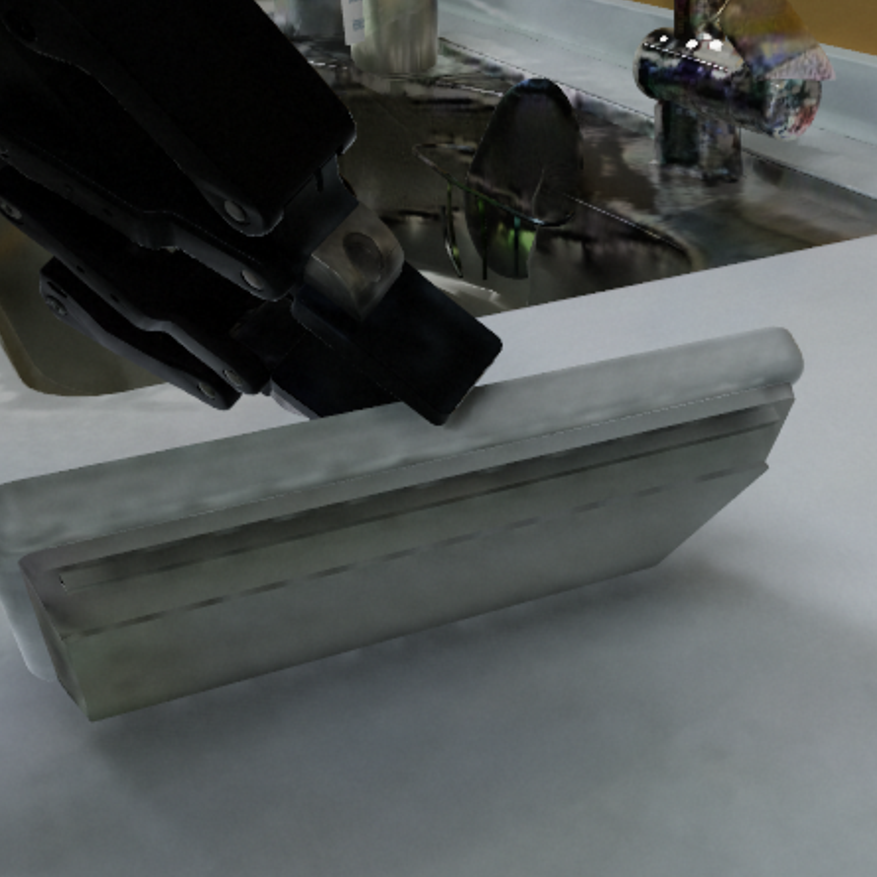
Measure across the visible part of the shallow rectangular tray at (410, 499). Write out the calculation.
True size ~ 16.8 cm
Edge pixels: (4, 611), (768, 455)
Size in pixels = sqrt((768 - 4)**2 + (611 - 455)**2) = 780 px
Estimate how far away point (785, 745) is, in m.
0.286
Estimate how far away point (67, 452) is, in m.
0.414
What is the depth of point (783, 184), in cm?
73.9
